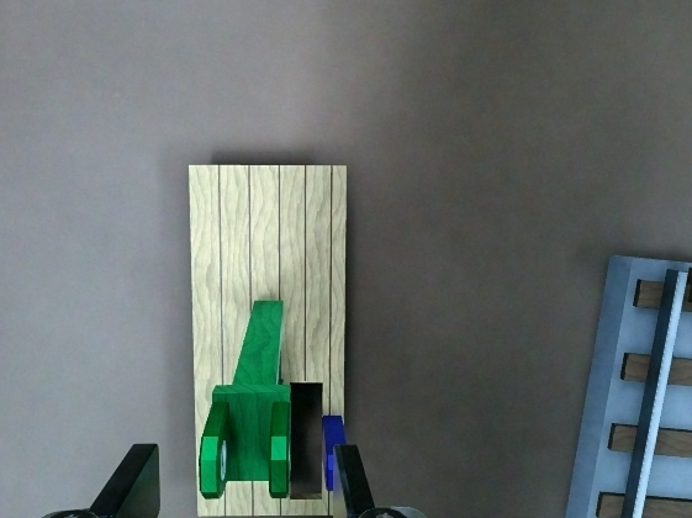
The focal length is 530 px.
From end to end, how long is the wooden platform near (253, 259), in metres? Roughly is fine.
0.20
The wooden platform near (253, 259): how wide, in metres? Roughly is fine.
0.08
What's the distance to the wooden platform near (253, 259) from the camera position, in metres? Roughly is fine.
0.29
